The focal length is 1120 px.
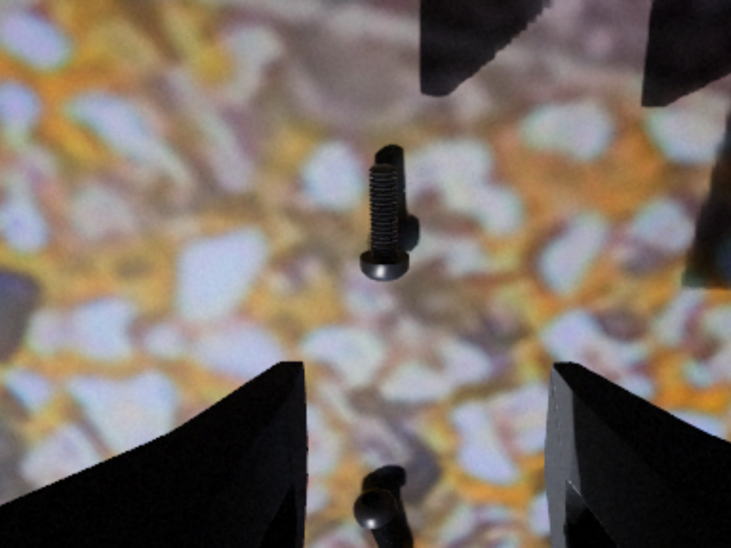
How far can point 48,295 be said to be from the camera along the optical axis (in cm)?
16.8

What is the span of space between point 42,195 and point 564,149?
0.074 meters

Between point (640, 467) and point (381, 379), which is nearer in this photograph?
point (640, 467)

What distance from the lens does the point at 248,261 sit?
16.3 cm

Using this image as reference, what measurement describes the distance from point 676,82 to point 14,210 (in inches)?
3.71

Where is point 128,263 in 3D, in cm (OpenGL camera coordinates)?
(-3.5, 0.2, -16.5)

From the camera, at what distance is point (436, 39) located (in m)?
0.146

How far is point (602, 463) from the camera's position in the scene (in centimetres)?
9.3

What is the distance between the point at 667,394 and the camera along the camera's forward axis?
0.553ft

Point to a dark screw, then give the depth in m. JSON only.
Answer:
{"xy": [389, 254], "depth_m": 0.155}

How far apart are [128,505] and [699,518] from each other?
1.38 inches

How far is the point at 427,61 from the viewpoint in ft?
0.484

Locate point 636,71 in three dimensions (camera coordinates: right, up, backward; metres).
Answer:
(0.036, 0.027, -0.146)

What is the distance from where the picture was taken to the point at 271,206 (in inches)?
6.25

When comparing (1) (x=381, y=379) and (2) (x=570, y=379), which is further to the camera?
(1) (x=381, y=379)

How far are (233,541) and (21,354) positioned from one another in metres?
0.104

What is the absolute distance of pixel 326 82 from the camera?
15.0 cm

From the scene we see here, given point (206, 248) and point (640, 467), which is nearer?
point (640, 467)
